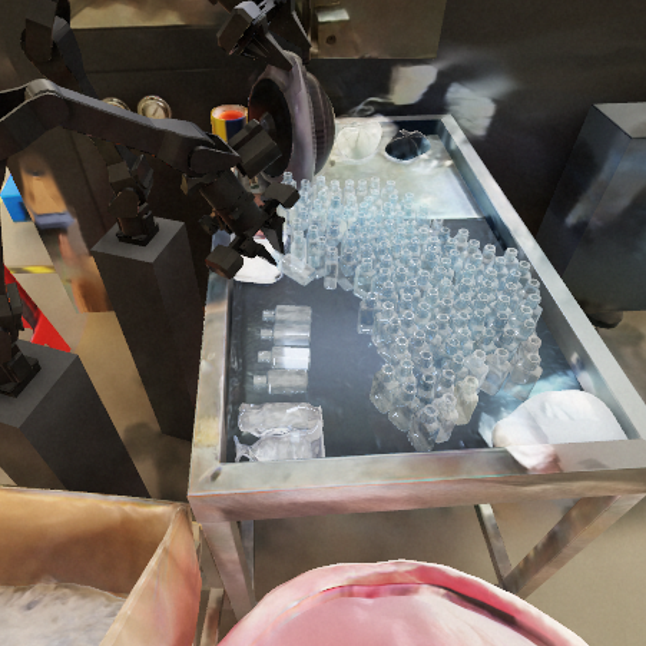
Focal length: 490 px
Question: Need depth of the clear bottle @ (284, 265) from the camera. (in meters)
Answer: 0.811 m

Question: I want to know how far the surface at (602, 589) is from the clear bottle @ (284, 265). (in meters)
Answer: 1.129 m

Question: So how far away from us is the surface at (37, 500) in this picture (meters)?
Answer: 0.731 m

Question: I'm wondering how far the silvery plastic packet @ (294, 414) is from the surface at (98, 490). (in meters)
Answer: 0.503 m

Question: Could you figure out which of the surface at (98, 490) and the silvery plastic packet @ (294, 414) is farther away?
Answer: the surface at (98, 490)

